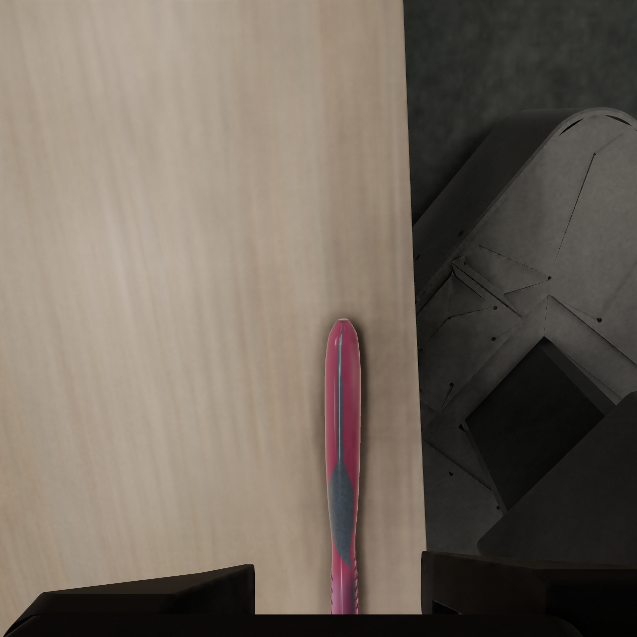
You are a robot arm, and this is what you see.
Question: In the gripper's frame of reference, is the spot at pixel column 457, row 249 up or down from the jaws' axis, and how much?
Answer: That's 4.3 inches up, gripper frame.

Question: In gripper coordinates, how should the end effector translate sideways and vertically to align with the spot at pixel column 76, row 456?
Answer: Move 3.1 inches to the left and 0.8 inches up.

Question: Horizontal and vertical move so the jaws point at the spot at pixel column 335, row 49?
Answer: 0.0 inches to the left and 5.2 inches up.

